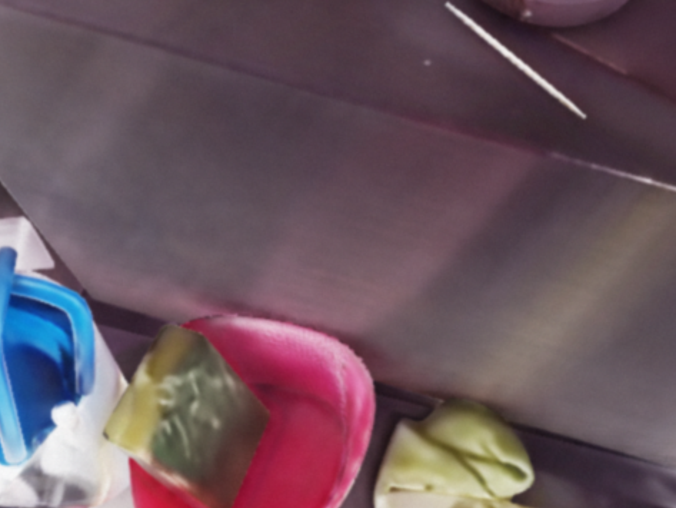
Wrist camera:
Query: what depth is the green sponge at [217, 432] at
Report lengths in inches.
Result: 17.8 in
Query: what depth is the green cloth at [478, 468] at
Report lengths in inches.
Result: 18.7 in
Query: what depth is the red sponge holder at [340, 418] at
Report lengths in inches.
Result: 19.9 in
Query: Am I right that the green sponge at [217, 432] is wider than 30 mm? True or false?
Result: true
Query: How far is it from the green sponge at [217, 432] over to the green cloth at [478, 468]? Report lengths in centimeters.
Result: 14.6 cm
